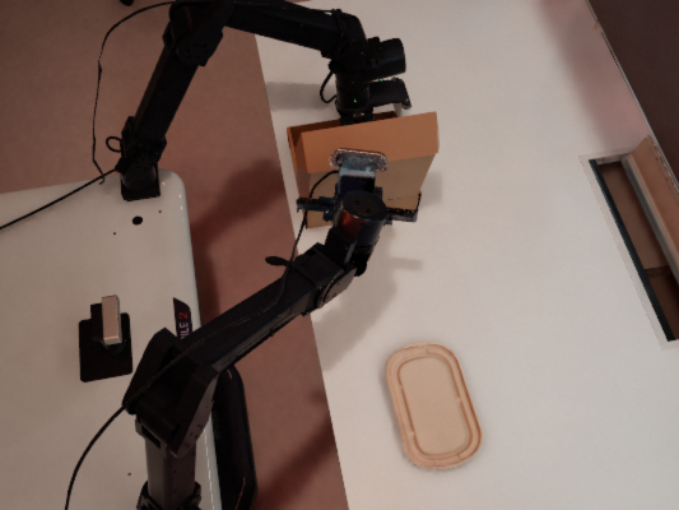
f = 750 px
Operator: Identify whichever of the point at <148, 420> and the point at <663, 18> lies farther from the camera.
(A) the point at <663, 18> (B) the point at <148, 420>
Robot: (A)
Operator: Is the beige lid located at <433, 407> further back in the scene than the point at <142, 1>?
(A) Yes (B) No
Robot: (B)
Operator: Looking at this photo, is the point at <459, 49> farther from the camera than the point at <251, 324>?
(A) No (B) Yes
Robot: (B)
Operator: Quick one: depth of the point at <663, 157>?
(A) 0.96 meters (B) 1.41 meters
Robot: (B)
Operator: Judging from the image, how far is the point at <663, 18> from the beige lid located at <433, 407>?
(A) 0.51 meters (B) 0.78 meters (C) 0.33 meters (D) 1.20 meters
Robot: (B)
Operator: What's the distance from my viewpoint to the point at <214, 137>?
(A) 1.35 meters (B) 2.37 meters (C) 4.15 meters
Robot: (B)
